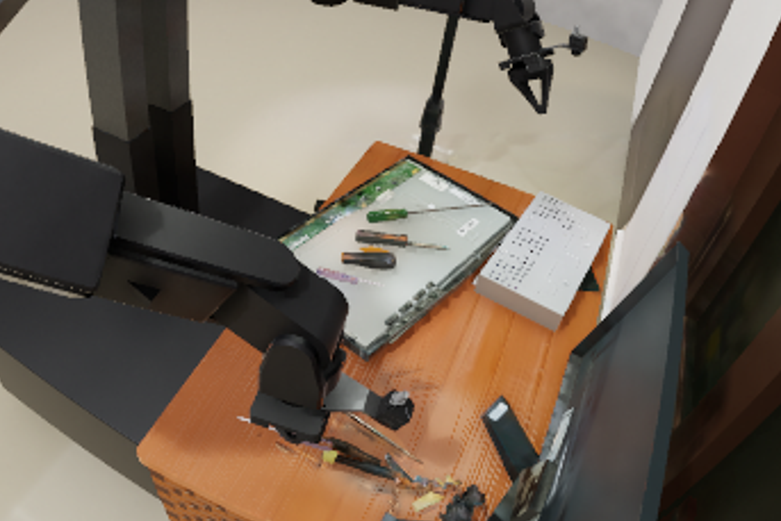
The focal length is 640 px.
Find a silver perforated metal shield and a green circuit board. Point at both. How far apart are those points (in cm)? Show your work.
Silver perforated metal shield: pixel (558, 246), depth ≈ 95.6 cm
Green circuit board: pixel (356, 201), depth ≈ 98.1 cm
Gap across the image ≈ 31.8 cm
Depth gap = 98.1 − 95.6 = 2.5 cm
Total distance = √(gap across the image² + depth gap²) = √(31.8² + 2.5²) = 31.9 cm
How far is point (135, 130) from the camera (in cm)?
82.8
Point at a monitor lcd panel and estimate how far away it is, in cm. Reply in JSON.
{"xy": [372, 326], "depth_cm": 80.6}
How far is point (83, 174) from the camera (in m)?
0.359
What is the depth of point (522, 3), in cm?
93.4
